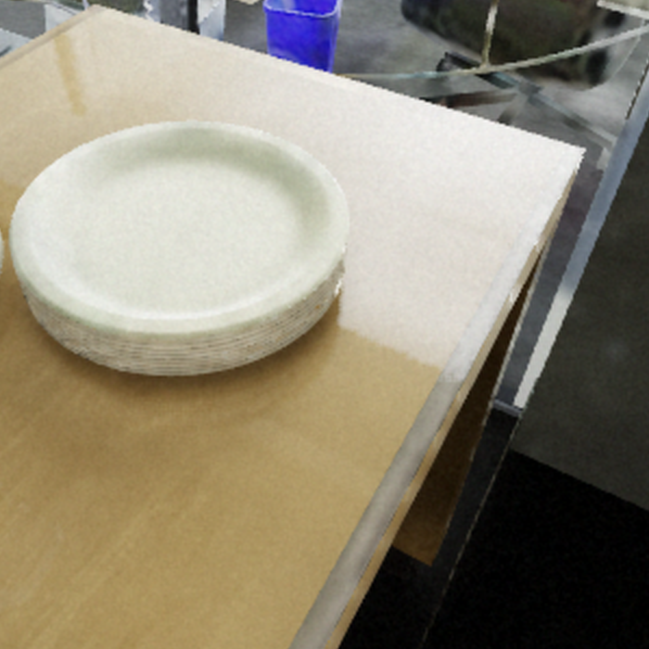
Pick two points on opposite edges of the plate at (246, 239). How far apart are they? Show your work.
Real size ≈ 22.0 cm
Opposite edges: (9, 230), (348, 230)
Apparent size = 348 - 9 = 339 px
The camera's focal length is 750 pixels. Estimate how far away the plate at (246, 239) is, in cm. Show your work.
Distance from the camera = focal length · real size / apparent size = 750 · 22.0 / 339 = 48.7 cm
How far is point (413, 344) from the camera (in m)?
0.483
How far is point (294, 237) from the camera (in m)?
0.505
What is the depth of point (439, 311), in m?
0.503
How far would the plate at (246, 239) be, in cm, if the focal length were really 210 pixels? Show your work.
Distance from the camera = focal length · real size / apparent size = 210 · 22.0 / 339 = 13.6 cm
